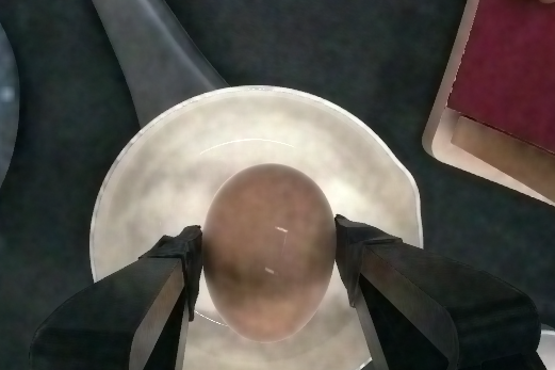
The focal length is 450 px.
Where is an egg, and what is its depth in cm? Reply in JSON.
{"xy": [291, 264], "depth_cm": 12.0}
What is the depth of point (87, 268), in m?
0.190
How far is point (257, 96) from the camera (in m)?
0.149
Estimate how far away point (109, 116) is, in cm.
16.8
